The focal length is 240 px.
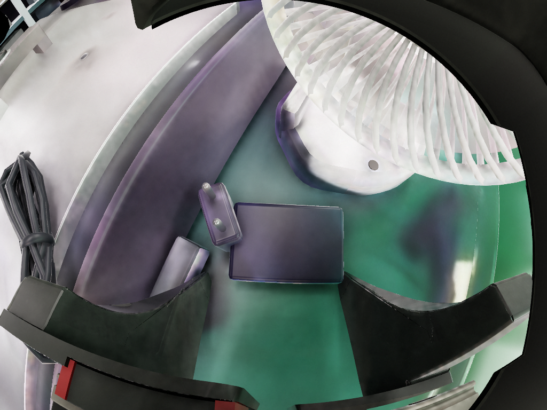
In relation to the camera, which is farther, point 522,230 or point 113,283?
point 522,230

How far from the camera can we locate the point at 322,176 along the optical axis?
14.9 centimetres

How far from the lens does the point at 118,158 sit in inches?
3.28

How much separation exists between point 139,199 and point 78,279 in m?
0.044

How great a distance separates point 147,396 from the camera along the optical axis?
0.023 meters

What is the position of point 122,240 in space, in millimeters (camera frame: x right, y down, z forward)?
(-65, 15, 88)

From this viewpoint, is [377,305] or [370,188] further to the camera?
[370,188]

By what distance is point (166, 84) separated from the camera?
95 mm

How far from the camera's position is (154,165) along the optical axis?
0.304 ft

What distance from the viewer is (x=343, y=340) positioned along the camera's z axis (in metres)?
0.140

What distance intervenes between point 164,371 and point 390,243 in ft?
0.529

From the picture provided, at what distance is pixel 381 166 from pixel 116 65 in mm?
169

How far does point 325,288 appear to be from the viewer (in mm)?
151

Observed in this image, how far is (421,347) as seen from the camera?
0.183 ft

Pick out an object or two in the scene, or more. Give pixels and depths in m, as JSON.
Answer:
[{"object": "black adapter cord", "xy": [34, 256], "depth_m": 0.052}]

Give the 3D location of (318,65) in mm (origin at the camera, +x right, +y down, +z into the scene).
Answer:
(18, -56, 84)

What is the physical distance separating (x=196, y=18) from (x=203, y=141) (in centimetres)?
7.4

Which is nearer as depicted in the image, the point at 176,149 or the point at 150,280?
the point at 176,149
